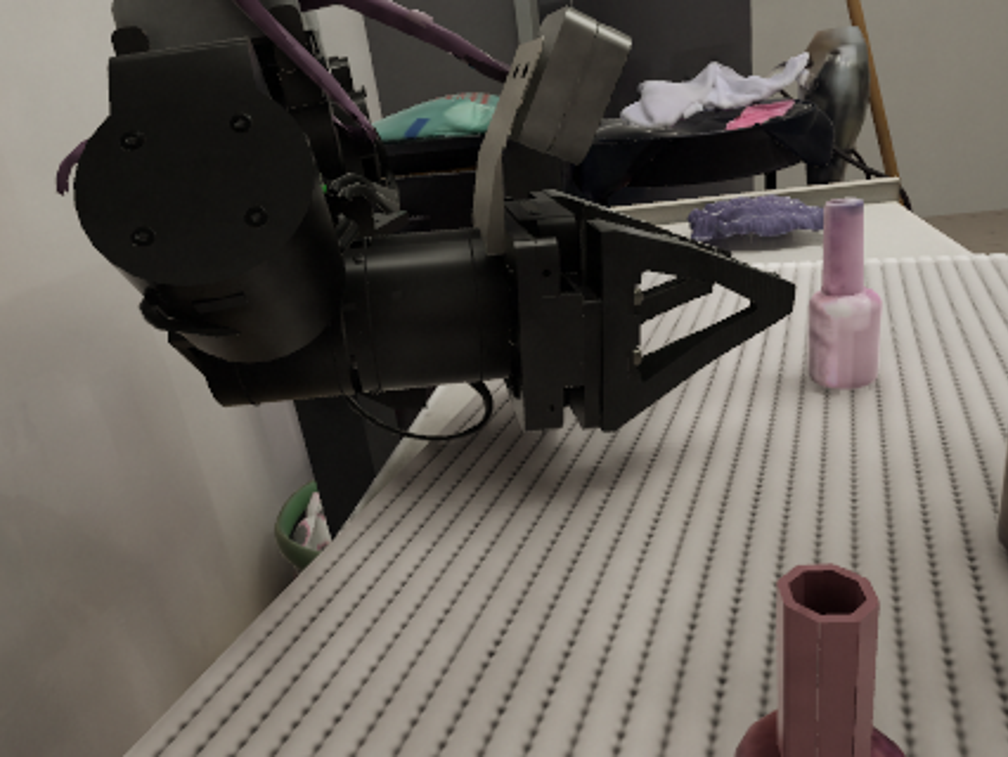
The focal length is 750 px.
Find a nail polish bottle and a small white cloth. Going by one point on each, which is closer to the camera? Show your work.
Nail polish bottle: at (843, 325), depth ≈ 28.9 cm
Small white cloth: at (656, 110), depth ≈ 120.7 cm
Depths: 28.9 < 120.7
Closer: nail polish bottle
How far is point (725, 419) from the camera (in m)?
0.292
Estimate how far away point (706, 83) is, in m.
1.273
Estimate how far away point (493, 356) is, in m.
0.261
